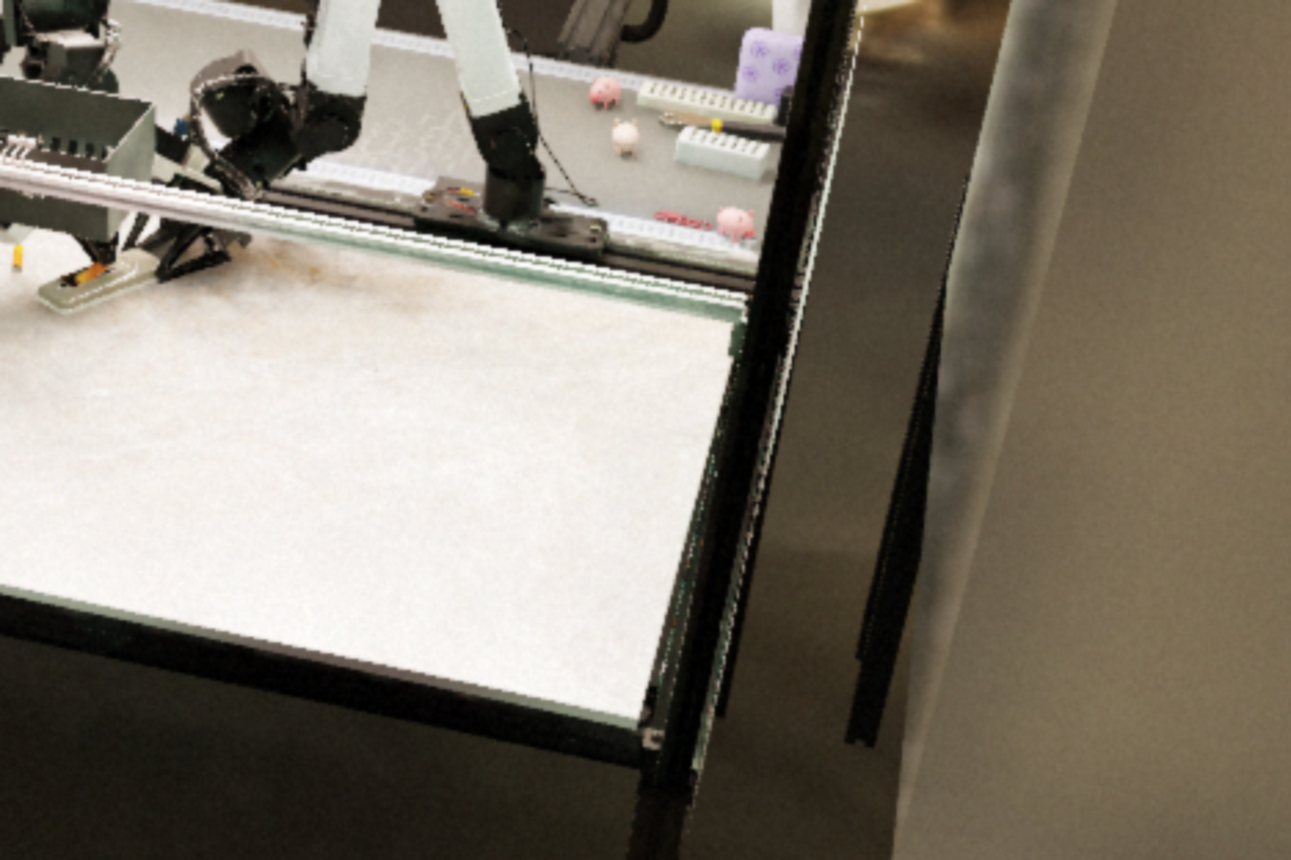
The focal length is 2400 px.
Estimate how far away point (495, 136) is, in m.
2.424
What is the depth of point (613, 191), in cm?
263.9
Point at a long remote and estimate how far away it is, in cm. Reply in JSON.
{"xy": [652, 97], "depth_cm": 281.9}
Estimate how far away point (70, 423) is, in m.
2.151
